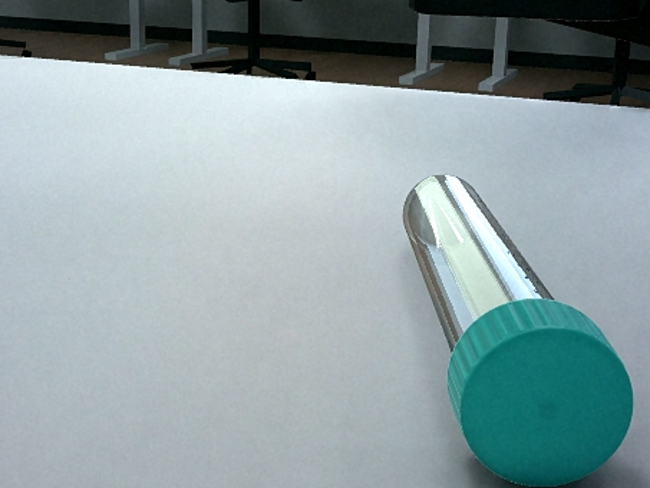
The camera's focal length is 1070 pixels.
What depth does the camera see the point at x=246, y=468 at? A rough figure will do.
About 13 cm.

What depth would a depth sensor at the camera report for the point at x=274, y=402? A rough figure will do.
About 15 cm.

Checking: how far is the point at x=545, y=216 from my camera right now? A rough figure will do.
About 25 cm.

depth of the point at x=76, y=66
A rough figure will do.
About 46 cm.

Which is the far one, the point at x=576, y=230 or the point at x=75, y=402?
The point at x=576, y=230.

